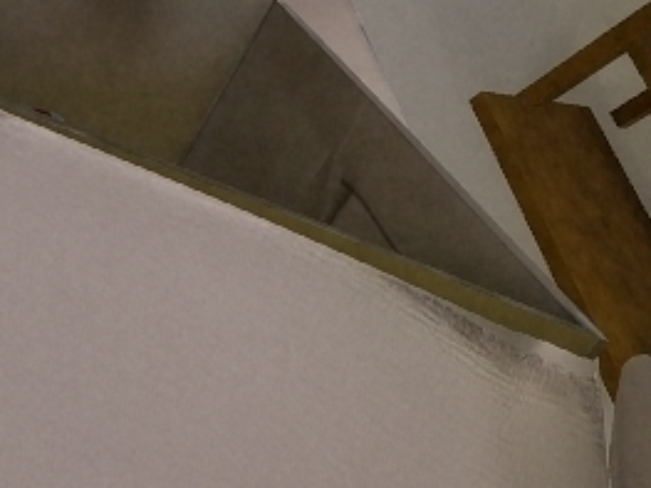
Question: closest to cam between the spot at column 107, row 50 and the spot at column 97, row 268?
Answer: the spot at column 97, row 268

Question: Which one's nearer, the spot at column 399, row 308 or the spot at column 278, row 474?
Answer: the spot at column 278, row 474

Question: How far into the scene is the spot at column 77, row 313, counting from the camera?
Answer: about 11.0 centimeters

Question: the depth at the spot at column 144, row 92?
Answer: about 31.9 centimeters

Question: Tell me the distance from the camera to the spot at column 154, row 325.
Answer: about 11.8 centimeters

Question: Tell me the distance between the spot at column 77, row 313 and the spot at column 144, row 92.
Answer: about 22.1 centimeters

